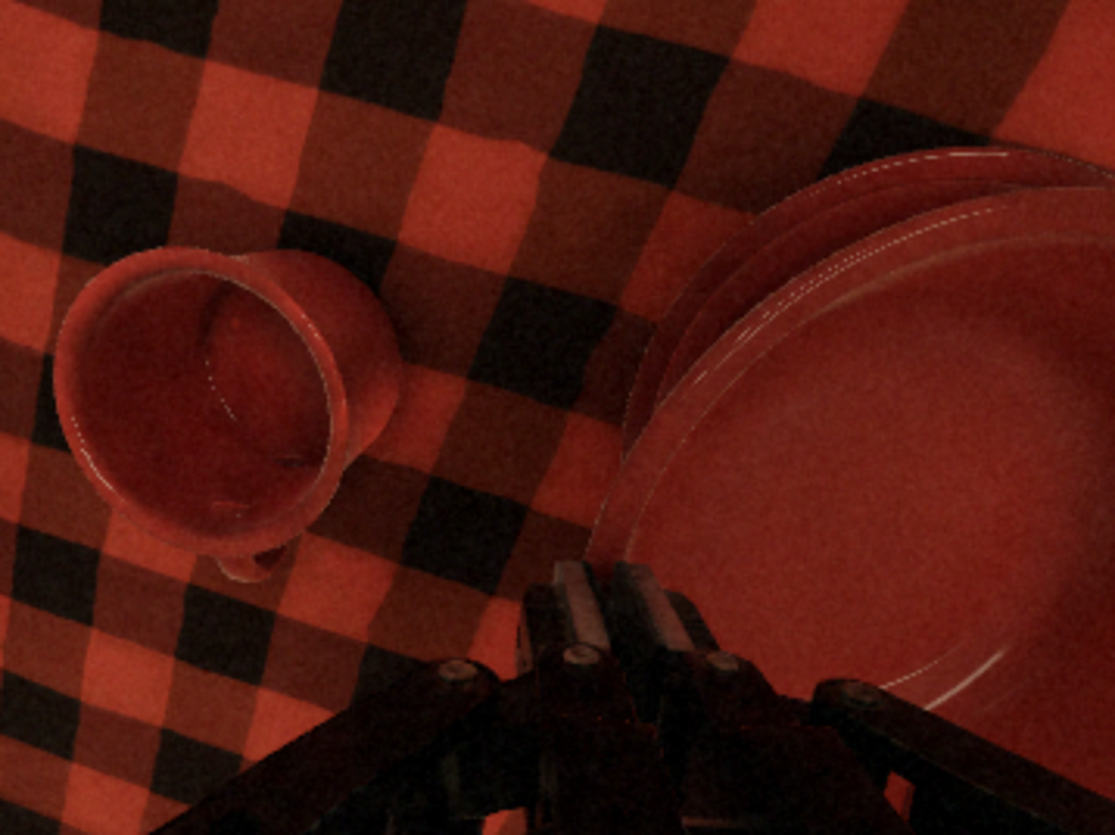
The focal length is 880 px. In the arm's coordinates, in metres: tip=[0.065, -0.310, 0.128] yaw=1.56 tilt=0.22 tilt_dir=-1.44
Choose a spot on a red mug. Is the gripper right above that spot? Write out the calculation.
Red mug: at (172, 434)
Spot straight below the gripper: (626, 411)
Offset right in the image ≈ -0.154 m
Offset up in the image ≈ -0.019 m
Image right, in the arm's axes = (cos(yaw), sin(yaw)) = (cos(1.56), sin(1.56)) = (0.011, 1.000)
Image up, in the arm's axes = (-sin(yaw), cos(yaw)) = (-1.000, 0.011)
Move = offset right × image right + offset up × image up = -0.154 × (0.011, 1.000) + (-0.019) × (-1.000, 0.011) = (0.017, -0.154) m
Goal = tip + move = (0.065, -0.310) + (0.017, -0.154) = (0.082, -0.464) m
Distance to move = √(0.017² + (-0.154)²) = 0.155 m
Lined up (within 0.02 m)? 0.155 ≥ 0.02, so no
